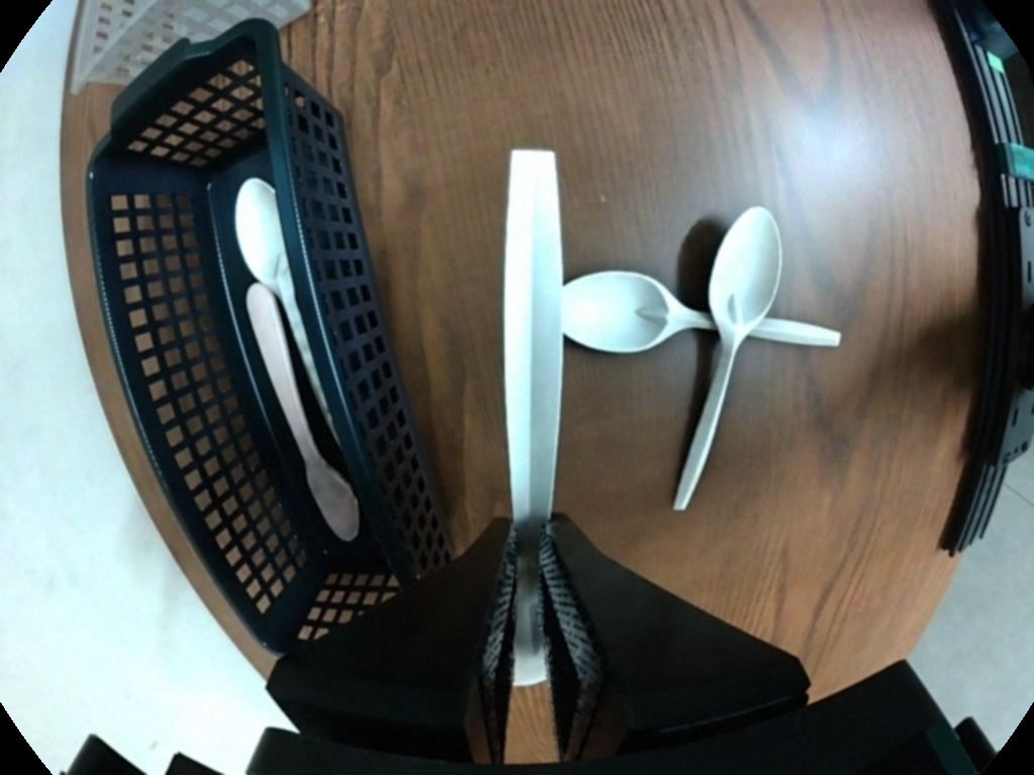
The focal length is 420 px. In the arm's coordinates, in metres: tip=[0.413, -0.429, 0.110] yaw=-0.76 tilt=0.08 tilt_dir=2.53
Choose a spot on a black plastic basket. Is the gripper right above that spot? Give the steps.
Black plastic basket: at (375, 435)
Going straight down, the gripper lands at: (539, 396)
Offset right in the picture ≈ -0.064 m
Offset up in the picture ≈ 0.002 m
Picture right, in the arm's axes = (cos(yaw), sin(yaw)) = (cos(-0.76), sin(-0.76)) = (0.725, -0.689)
Picture up, in the arm's axes = (-sin(yaw), cos(yaw)) = (0.689, 0.725)
Move = offset right * picture right + offset up * picture up = -0.064 * (0.725, -0.689) + 0.002 * (0.689, 0.725) = (-0.045, 0.046) m
Goal = tip + move = (0.413, -0.429) + (-0.045, 0.046) = (0.368, -0.383) m
Distance to move = sqrt((-0.045)^2 + 0.046^2) = 0.064 m
Lined up (within 0.02 m)? 0.064 >= 0.02, so no
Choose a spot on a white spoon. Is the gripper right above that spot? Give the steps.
White spoon: at (634, 304)
Going straight down, the gripper lands at: (539, 396)
Offset right in the picture ≈ 0.044 m
Offset up in the picture ≈ 0.048 m
Picture right, in the arm's axes = (cos(yaw), sin(yaw)) = (cos(-0.76), sin(-0.76)) = (0.725, -0.689)
Picture up, in the arm's axes = (-sin(yaw), cos(yaw)) = (0.689, 0.725)
Move = offset right * picture right + offset up * picture up = 0.044 * (0.725, -0.689) + 0.048 * (0.689, 0.725) = (0.065, 0.004) m
Goal = tip + move = (0.413, -0.429) + (0.065, 0.004) = (0.478, -0.425) m
Distance to move = sqrt(0.065^2 + 0.004^2) = 0.065 m
Lined up (within 0.02 m)? 0.065 >= 0.02, so no
